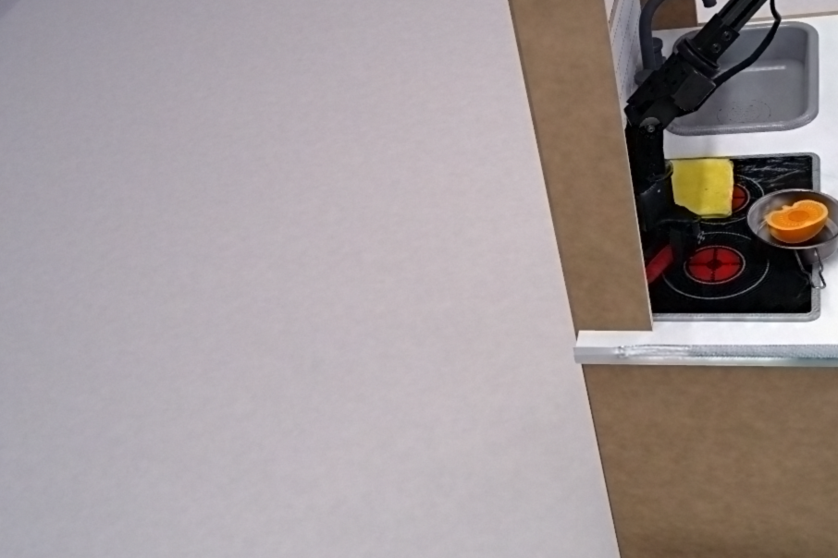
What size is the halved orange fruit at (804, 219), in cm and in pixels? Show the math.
Physical size ~ 5.9 cm
Edge pixels: (768, 230), (827, 213)
Size in the image = sqrt((827 - 768)**2 + (230 - 213)**2) = 61 px
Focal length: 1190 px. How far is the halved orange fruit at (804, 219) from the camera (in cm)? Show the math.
Distance = focal length * physical size / size in the image = 1190 * 5.9 / 61 = 115.1 cm
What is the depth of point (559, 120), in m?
1.05
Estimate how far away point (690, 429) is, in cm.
123.6
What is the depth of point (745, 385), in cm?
117.5
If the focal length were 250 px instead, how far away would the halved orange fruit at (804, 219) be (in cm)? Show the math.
Distance = focal length * physical size / size in the image = 250 * 5.9 / 61 = 24.2 cm
